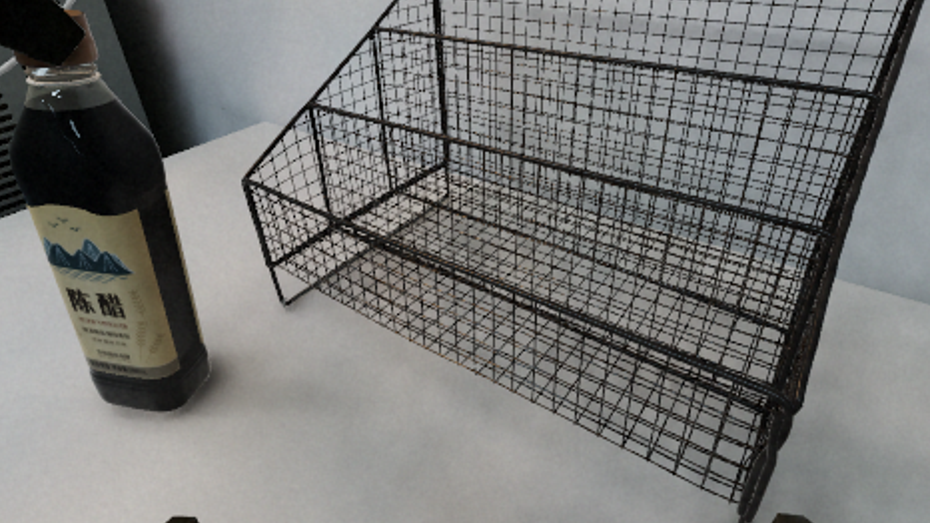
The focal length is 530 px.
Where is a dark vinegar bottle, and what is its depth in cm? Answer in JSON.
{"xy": [78, 126], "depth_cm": 26.3}
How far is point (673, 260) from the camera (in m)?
0.478
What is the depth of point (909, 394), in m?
0.344
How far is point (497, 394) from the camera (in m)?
0.356
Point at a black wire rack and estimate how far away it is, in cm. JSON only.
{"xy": [795, 348], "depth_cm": 25.7}
